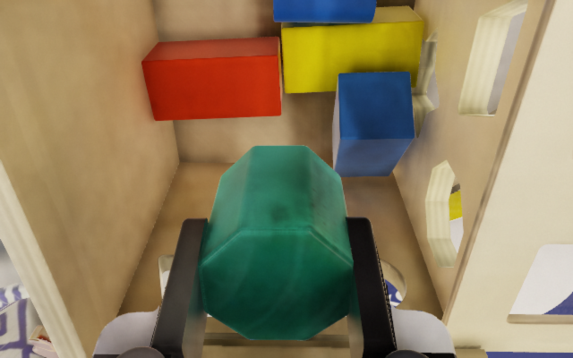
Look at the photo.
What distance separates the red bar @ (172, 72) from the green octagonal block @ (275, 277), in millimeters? About 118 millimetres apart.
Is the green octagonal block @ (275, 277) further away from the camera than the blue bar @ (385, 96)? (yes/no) no
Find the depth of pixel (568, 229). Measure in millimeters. The depth is 119 millimetres.
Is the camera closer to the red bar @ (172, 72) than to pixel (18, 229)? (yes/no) no
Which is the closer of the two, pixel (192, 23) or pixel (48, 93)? Pixel (48, 93) is the nearer one.
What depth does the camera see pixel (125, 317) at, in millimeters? The depth is 93 millimetres.
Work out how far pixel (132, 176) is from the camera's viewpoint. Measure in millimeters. Looks like 174 millimetres.
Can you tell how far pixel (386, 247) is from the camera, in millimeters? Around 189 millimetres.
